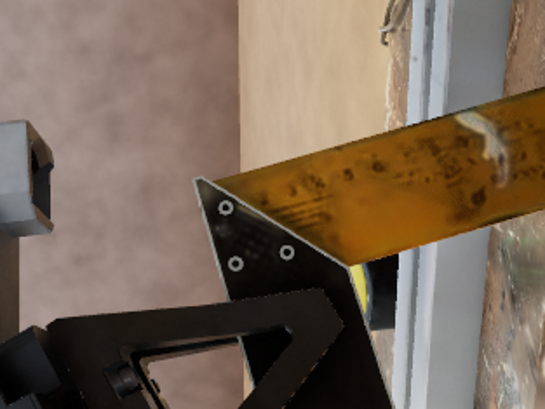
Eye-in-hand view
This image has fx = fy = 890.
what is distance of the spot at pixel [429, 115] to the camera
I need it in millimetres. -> 599
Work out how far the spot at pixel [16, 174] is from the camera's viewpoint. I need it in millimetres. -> 268
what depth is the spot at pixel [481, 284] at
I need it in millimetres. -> 625
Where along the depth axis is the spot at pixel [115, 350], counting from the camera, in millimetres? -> 245
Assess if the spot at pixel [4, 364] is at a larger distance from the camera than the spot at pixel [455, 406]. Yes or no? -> No.
